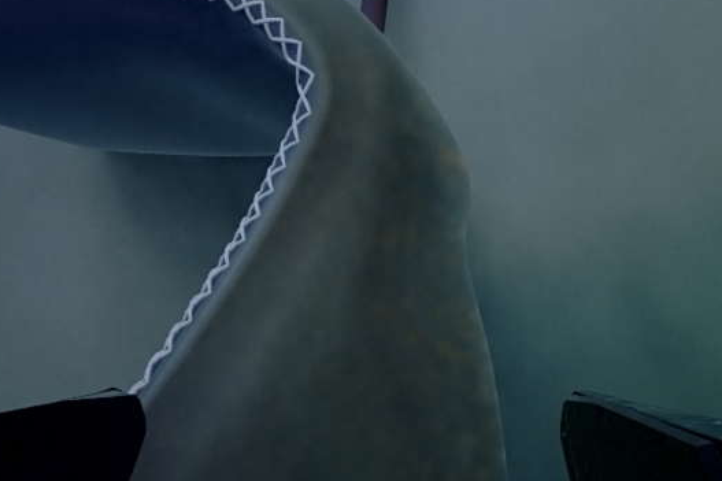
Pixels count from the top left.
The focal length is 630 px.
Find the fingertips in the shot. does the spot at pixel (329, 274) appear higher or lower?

In the shot, the spot at pixel (329, 274) appears higher than the fingertips.

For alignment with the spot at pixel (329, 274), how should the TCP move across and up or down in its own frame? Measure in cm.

To center the spot at pixel (329, 274) on the tool axis, the gripper moves 1.4 cm left and 4.4 cm down.

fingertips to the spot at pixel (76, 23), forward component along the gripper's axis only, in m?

To be level with the spot at pixel (76, 23), the gripper must still advance 0.191 m.

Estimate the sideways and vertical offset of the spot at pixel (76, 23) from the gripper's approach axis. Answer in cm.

The sideways and vertical offset from the gripper's axis to the spot at pixel (76, 23) is 13.3 cm left and 2.4 cm up.

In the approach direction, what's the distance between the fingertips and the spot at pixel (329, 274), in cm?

Ignoring sideways offset, the spot at pixel (329, 274) is ahead of the fingertips along the gripper's pointing direction by 9.5 cm.

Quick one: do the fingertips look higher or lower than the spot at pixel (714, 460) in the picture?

The fingertips are higher in the picture.

